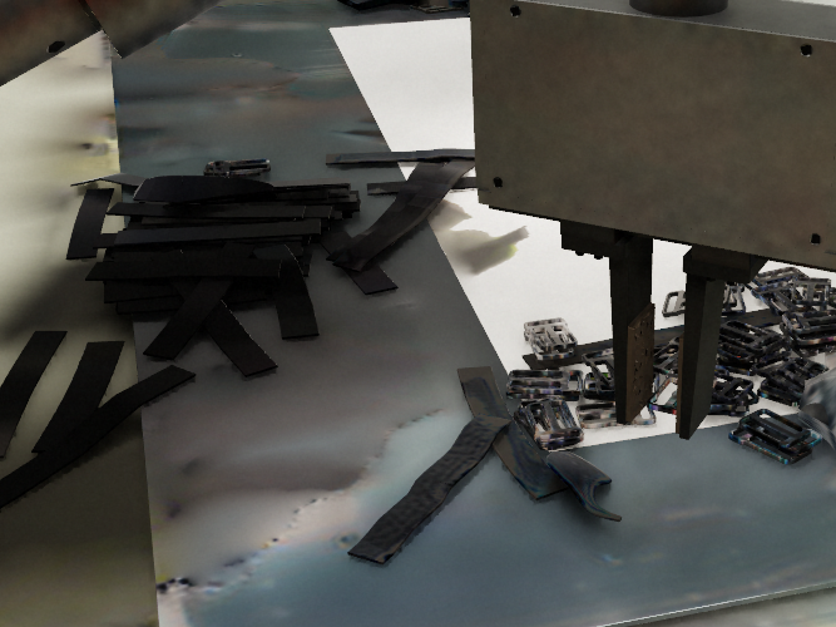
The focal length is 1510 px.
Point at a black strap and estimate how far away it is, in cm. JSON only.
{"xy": [256, 215], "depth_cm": 85.5}
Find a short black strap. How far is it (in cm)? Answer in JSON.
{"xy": [493, 403], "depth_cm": 70.1}
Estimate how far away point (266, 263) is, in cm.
80.1
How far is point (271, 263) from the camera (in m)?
0.80
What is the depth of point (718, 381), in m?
0.70
